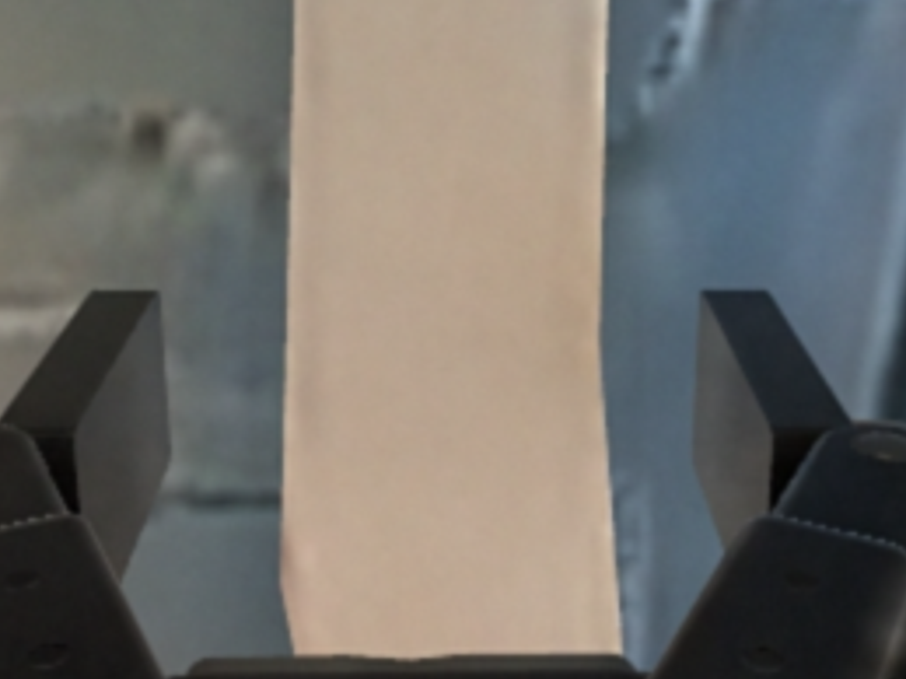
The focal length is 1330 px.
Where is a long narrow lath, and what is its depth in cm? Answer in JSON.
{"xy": [446, 141], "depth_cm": 15.1}
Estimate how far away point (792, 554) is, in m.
0.089
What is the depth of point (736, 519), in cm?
13.5
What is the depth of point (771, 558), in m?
0.088
